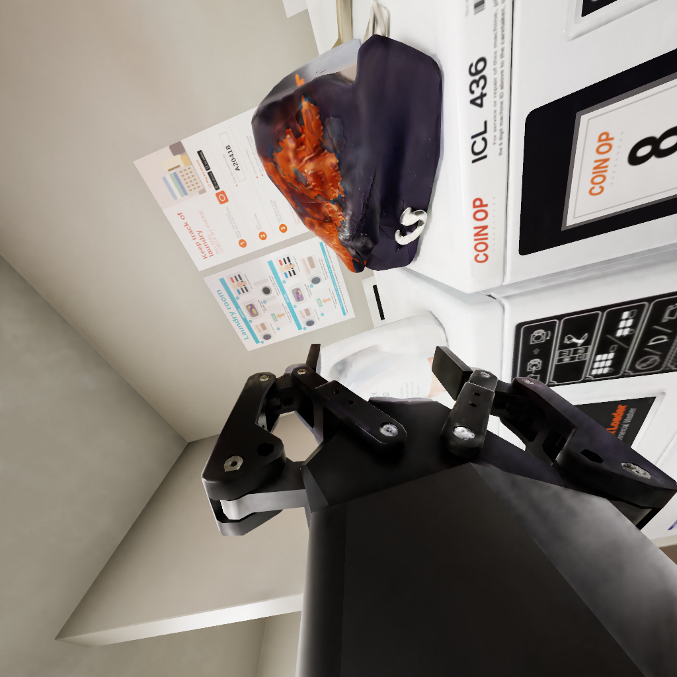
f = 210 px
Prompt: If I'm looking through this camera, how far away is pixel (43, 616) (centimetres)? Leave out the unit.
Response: 73.8

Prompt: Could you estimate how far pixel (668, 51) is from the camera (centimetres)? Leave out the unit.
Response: 13.9

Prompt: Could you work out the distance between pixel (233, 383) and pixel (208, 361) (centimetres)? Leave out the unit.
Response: 18.3

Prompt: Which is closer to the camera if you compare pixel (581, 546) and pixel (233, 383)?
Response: pixel (581, 546)

